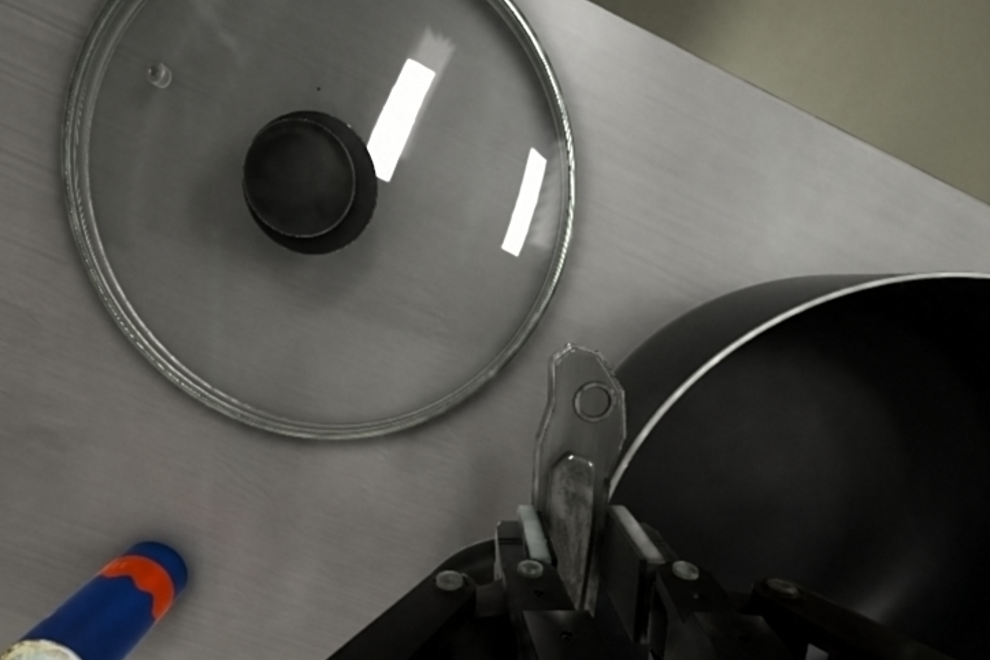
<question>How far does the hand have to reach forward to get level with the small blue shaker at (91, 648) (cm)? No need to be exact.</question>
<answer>6</answer>
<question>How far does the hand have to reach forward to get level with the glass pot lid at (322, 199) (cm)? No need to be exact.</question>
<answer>8</answer>
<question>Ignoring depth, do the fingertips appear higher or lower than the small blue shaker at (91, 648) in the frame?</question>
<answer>Higher</answer>
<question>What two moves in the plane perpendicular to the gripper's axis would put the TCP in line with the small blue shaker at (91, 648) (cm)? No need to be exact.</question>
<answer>left by 19; down by 8</answer>
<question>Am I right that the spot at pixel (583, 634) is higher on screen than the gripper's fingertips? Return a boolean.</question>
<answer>False</answer>
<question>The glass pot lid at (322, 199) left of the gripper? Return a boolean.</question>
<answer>True</answer>
